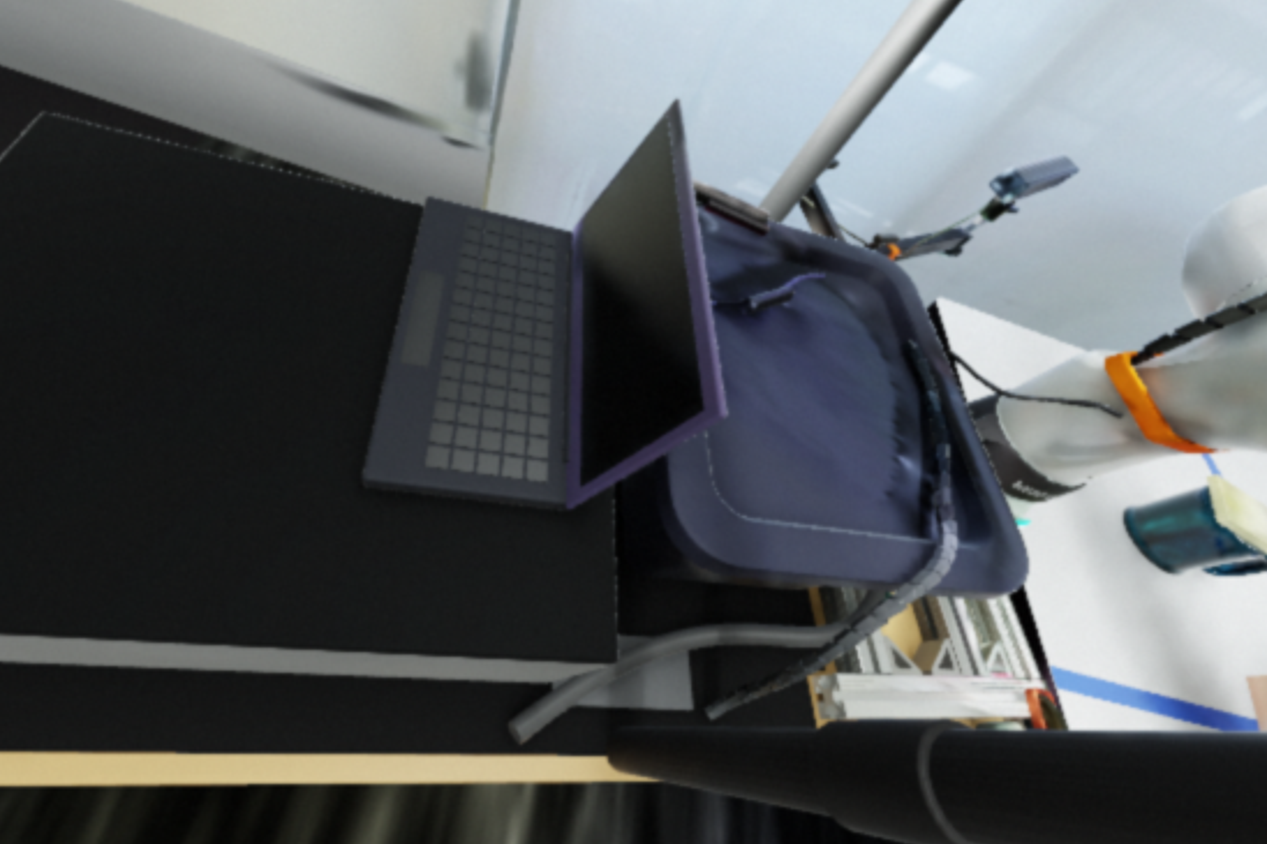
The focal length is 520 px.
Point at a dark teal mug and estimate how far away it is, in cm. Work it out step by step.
Location: (1212, 546)
Edges: (1202, 486), (1202, 568)
Size in pixels = 568 - 486 = 82 px
True size ≈ 11.0 cm
Distance from the camera = focal length · true size / size in pixels = 520 · 11.0 / 82 = 69.8 cm
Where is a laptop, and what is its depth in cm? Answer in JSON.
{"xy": [627, 352], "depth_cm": 33.7}
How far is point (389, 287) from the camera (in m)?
0.411
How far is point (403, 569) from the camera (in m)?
0.314
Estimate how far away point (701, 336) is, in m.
0.280
